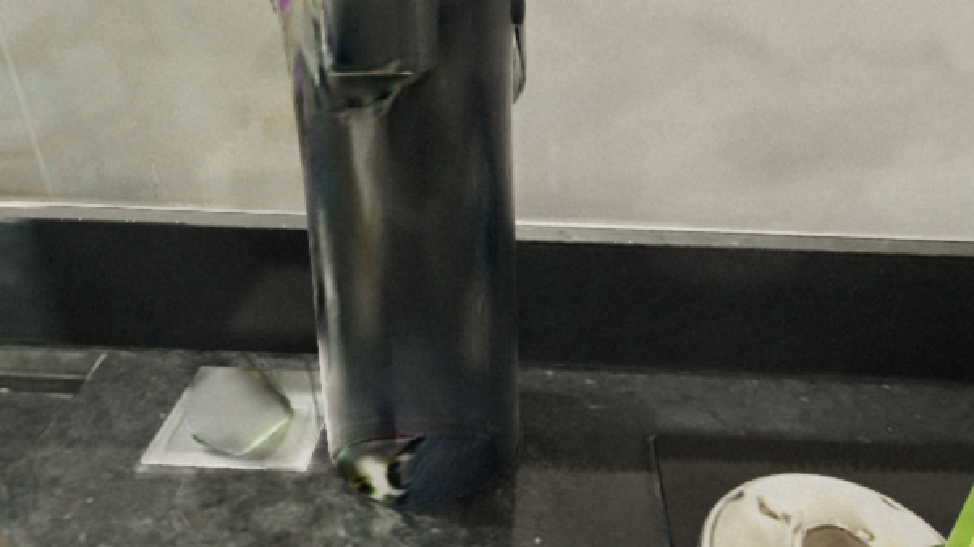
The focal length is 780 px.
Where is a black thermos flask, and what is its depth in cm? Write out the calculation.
Position in the image: (398, 337)
Opposite edges: (304, 190), (514, 185)
Apparent size = √((514 − 304)² + (190 − 185)²) = 210 px
True size ≈ 9.9 cm
Distance = focal length × true size ÷ apparent size = 780 × 9.9 ÷ 210 = 36.8 cm
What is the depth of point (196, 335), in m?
0.545
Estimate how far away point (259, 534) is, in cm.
41.0
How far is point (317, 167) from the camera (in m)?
0.348
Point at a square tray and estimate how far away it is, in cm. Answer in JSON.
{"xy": [272, 432], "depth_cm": 47.2}
